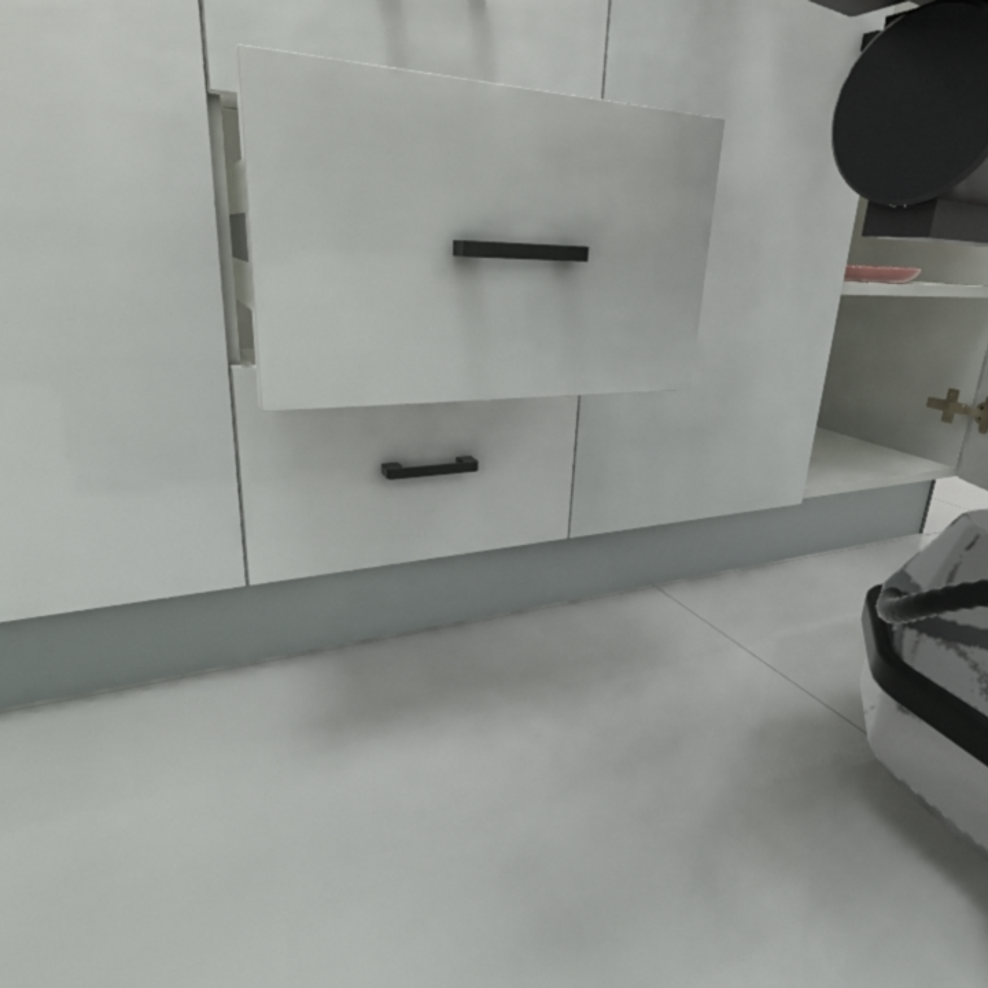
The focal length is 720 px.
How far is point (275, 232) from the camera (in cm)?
46.8
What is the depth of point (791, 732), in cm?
73.1
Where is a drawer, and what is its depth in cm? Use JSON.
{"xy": [449, 290], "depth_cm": 53.1}
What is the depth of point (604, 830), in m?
0.595
